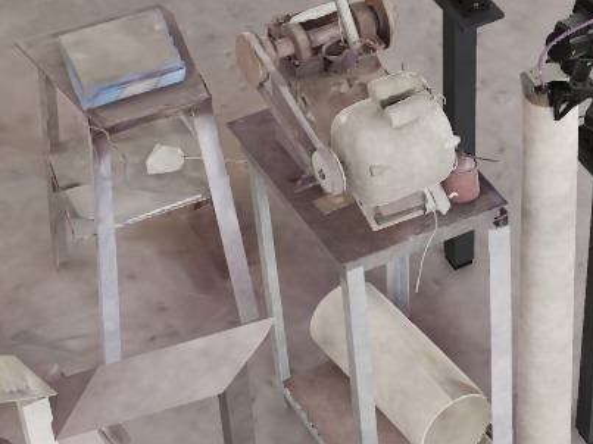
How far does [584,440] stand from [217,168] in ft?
3.450

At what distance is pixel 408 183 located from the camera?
360.2 cm

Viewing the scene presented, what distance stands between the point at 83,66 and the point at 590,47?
1215 millimetres

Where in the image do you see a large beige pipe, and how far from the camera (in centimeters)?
[554, 147], 375.2 centimeters

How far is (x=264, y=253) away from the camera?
4.309m

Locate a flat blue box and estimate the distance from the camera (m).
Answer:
(99, 69), 4.273 m

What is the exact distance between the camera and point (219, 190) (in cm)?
449.4

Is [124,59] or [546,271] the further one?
[124,59]

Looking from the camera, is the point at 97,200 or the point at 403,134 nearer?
the point at 403,134

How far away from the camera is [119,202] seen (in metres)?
4.521

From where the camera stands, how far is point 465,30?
4258 millimetres

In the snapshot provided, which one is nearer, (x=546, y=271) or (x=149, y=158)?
(x=546, y=271)

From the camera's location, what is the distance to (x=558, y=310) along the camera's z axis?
4.064 m

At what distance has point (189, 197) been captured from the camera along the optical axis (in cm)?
451.9

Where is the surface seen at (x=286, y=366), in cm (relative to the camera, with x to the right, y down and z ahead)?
(-2.4, 33.7, 459.7)

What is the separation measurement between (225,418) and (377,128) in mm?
732

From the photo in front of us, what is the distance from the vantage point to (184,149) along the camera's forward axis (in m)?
4.634

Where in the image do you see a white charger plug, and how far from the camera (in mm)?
(159, 153), 4530 mm

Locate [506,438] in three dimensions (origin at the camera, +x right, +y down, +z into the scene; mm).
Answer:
(462, 477, 4339)

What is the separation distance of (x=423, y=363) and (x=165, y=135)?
0.844 metres
